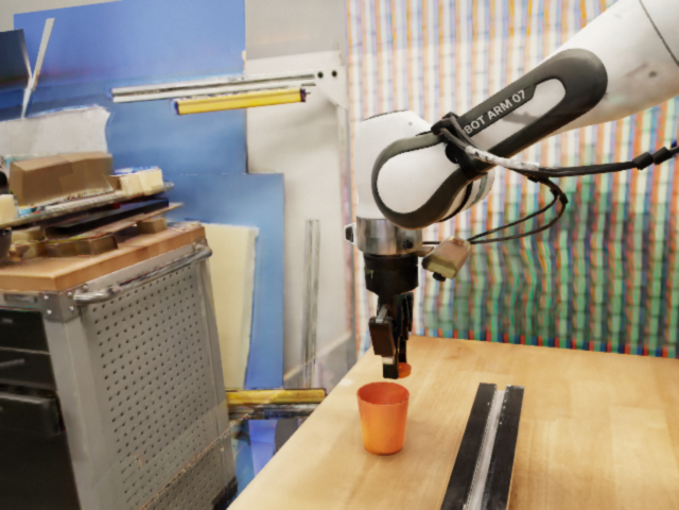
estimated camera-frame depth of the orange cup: 798 millimetres
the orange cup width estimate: 68 millimetres
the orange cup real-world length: 106 millimetres
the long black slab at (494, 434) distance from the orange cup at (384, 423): 150 millimetres
